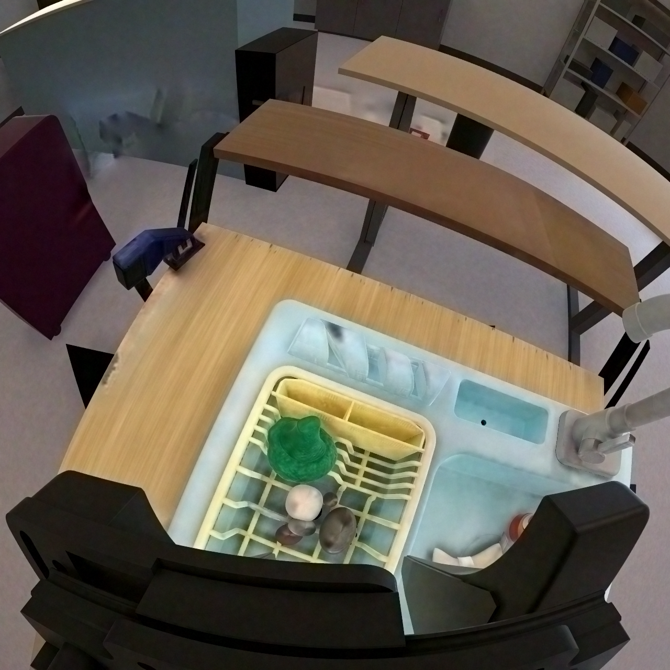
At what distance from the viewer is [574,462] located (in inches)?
9.21

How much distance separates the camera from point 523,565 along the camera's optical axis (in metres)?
0.047

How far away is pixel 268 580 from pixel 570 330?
5.490 ft

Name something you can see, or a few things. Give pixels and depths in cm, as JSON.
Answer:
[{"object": "yellow dish rack", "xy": [391, 440], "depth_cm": 23.4}, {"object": "green broccoli", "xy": [305, 462], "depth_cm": 21.1}, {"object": "grey faucet spout", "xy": [603, 436], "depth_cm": 21.0}]

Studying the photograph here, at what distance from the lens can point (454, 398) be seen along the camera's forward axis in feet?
0.849

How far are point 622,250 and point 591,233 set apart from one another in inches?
2.73

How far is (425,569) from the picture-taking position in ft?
0.321

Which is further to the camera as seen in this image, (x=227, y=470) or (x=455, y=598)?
(x=227, y=470)

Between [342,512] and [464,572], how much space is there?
6.81 inches

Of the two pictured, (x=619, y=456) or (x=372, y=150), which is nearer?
(x=619, y=456)

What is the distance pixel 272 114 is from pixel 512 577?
520 millimetres

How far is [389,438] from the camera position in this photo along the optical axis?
23.4 cm

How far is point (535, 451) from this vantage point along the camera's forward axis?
245 mm

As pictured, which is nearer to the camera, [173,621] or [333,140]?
[173,621]

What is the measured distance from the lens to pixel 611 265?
14.37 inches

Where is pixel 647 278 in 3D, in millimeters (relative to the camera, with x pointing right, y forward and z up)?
(1139, 882, 207)

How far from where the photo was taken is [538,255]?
0.346 metres

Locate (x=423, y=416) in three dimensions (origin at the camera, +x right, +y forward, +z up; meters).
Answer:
(0.065, 0.243, -0.060)
